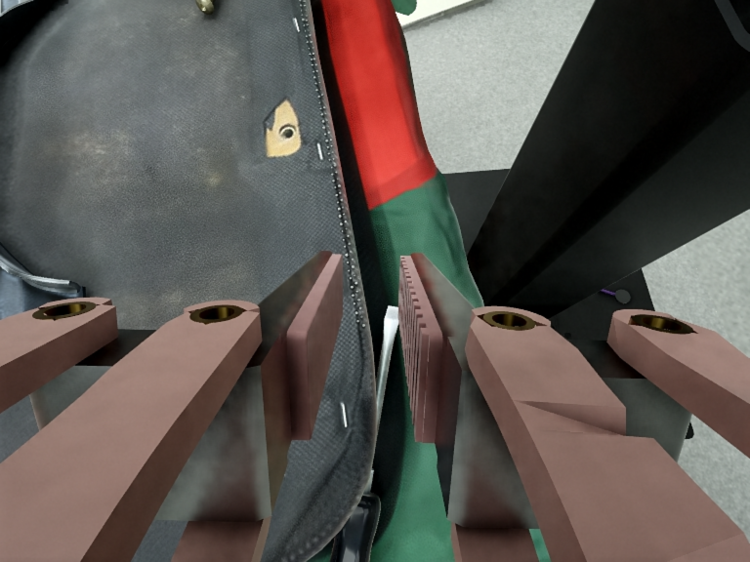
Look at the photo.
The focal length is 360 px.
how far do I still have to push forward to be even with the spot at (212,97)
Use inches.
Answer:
About 5.1 in.
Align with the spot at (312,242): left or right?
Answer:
Left.
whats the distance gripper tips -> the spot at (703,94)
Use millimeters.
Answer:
About 198 mm.
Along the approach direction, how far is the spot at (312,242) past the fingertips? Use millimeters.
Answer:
About 77 mm.
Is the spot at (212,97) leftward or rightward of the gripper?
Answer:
Left.
